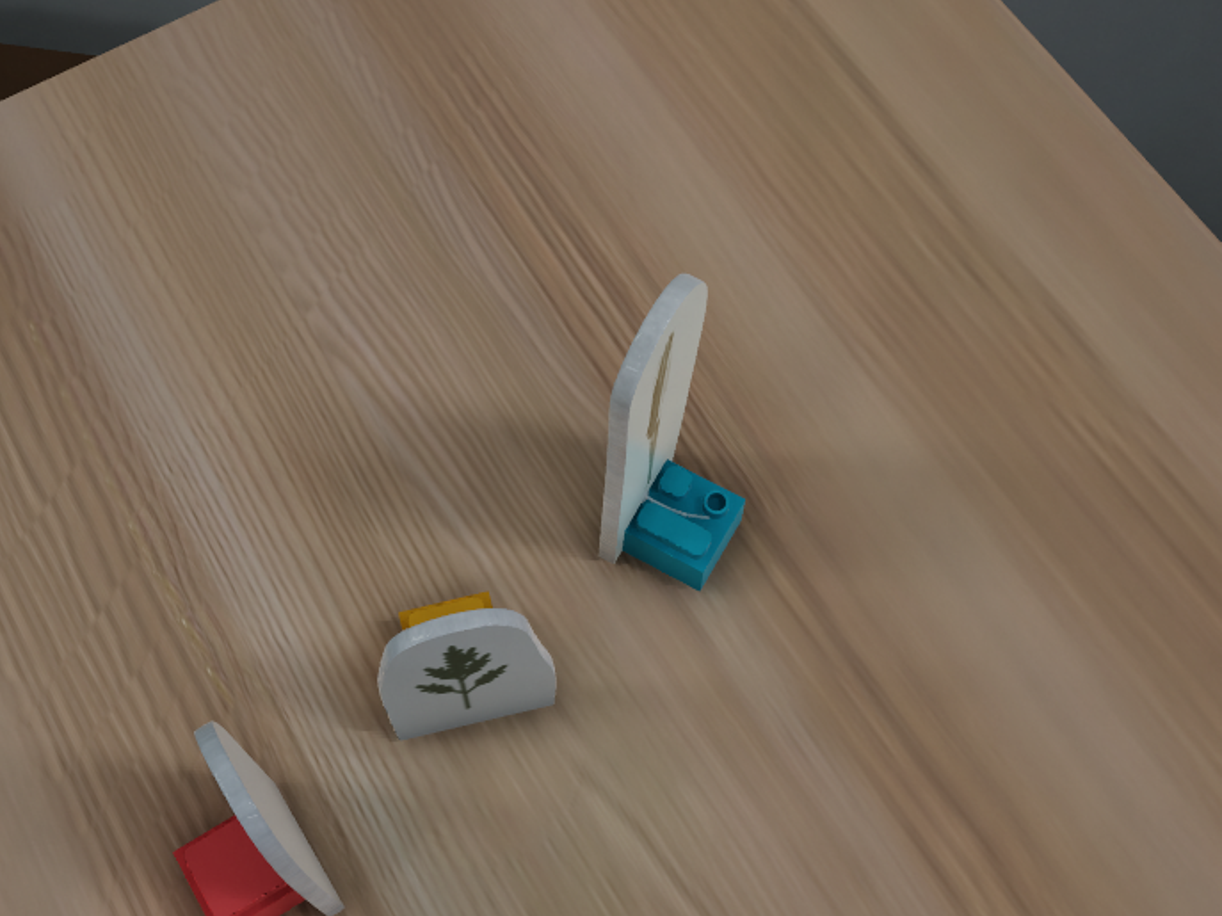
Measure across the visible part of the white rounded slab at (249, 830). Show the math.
Actual size: about 3.8 cm
Edge pixels: (181, 869), (288, 809)
Size in the image = sqrt((288 - 181)^2 + (869 - 809)^2) = 123 px
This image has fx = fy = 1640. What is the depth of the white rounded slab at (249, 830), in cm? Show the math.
Distance from the camera = focal length * actual size / size in the image = 1640 * 3.8 / 123 = 50.7 cm
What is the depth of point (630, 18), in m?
0.689
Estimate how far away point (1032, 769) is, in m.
0.550
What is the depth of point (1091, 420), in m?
0.604
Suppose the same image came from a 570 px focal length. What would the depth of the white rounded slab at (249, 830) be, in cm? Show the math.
Distance from the camera = focal length * actual size / size in the image = 570 * 3.8 / 123 = 17.6 cm
